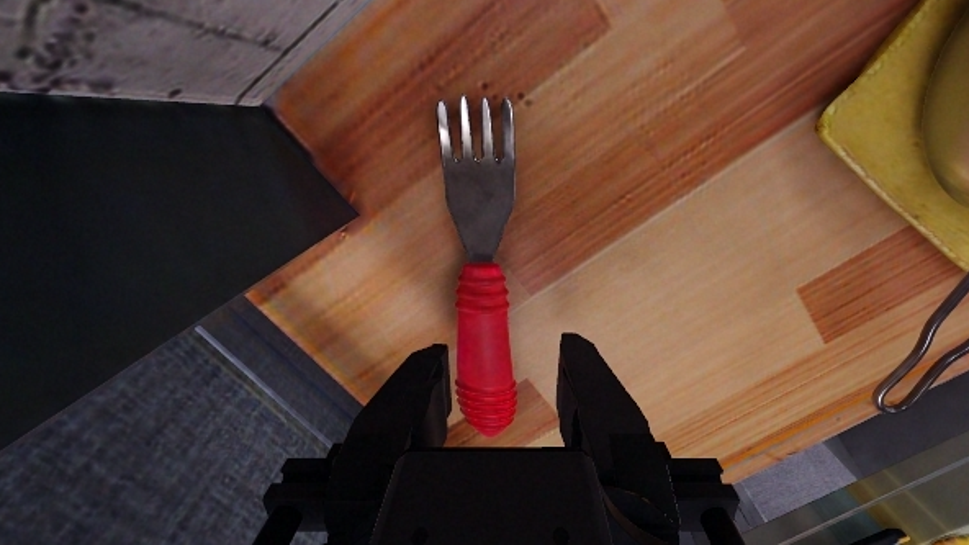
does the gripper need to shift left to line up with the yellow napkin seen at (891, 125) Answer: Nope.
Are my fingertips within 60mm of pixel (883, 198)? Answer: Nope.
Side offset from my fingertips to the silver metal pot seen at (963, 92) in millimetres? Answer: Right by 131mm.
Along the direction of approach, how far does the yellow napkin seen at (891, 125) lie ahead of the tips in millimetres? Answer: Approx. 26mm.
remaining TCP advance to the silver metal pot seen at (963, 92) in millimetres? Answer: Approx. 12mm.
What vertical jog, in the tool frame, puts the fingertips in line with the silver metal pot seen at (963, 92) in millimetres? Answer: Up by 88mm.
